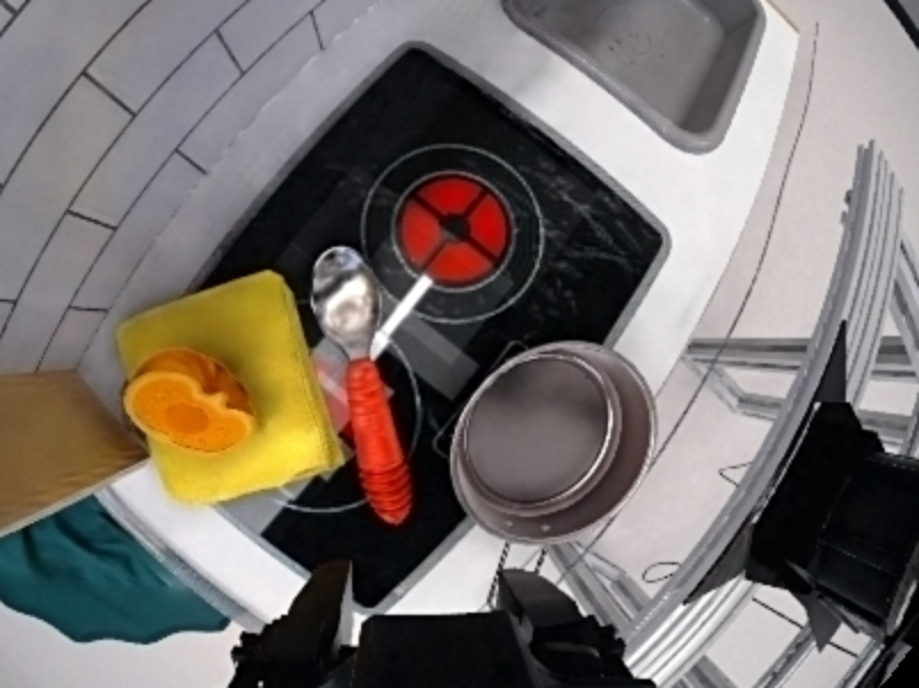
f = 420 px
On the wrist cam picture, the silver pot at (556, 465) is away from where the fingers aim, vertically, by 1.7 cm up.
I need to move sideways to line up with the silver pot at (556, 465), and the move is 6.8 cm to the right.
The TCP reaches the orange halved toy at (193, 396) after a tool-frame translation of 9.3 cm to the left, 5.8 cm up and 3.0 cm forward.
